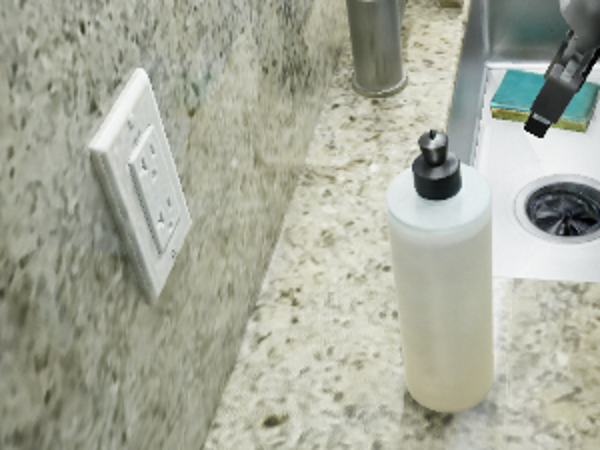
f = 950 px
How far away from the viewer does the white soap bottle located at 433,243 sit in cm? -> It's 53 centimetres away.
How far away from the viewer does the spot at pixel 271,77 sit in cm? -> It's 75 centimetres away.
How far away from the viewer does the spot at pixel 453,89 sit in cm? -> It's 91 centimetres away.
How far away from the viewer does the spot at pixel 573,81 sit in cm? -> It's 78 centimetres away.
